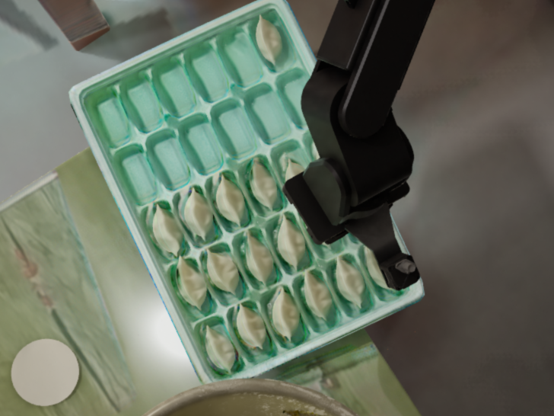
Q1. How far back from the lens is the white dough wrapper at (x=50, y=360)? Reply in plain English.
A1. The depth is 1.92 meters.

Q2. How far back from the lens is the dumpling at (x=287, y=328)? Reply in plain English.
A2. The depth is 1.90 meters.

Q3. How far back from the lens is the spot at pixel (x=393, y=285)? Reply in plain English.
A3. The depth is 1.78 meters.

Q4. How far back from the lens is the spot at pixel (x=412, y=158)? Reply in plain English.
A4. The depth is 1.72 meters.

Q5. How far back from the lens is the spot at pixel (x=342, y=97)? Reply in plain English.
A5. The depth is 1.66 meters.

